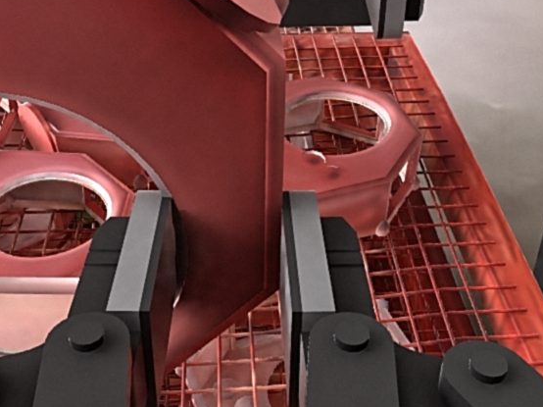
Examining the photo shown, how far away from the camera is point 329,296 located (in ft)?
0.400

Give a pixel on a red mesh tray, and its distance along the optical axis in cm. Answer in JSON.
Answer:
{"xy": [530, 319], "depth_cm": 38.6}

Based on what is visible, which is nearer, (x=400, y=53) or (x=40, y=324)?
(x=40, y=324)

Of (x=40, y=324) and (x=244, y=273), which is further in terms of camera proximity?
(x=40, y=324)

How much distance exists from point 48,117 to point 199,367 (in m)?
0.171

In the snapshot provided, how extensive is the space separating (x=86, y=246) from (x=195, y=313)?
0.230 metres

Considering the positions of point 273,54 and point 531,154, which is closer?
point 273,54

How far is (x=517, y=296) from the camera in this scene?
397 millimetres

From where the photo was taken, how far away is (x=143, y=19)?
0.120m

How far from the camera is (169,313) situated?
0.145 m

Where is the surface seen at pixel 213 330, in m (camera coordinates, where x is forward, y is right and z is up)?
(0.159, -0.012, -0.026)

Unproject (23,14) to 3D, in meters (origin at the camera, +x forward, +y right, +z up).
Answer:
(0.120, -0.039, 0.030)

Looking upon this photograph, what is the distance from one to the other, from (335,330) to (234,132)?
0.127ft

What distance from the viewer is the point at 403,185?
0.456 meters

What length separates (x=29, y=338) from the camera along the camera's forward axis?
18.4cm

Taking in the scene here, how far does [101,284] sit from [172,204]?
0.076ft

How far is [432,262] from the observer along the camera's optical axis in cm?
50.6

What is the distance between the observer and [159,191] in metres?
0.147
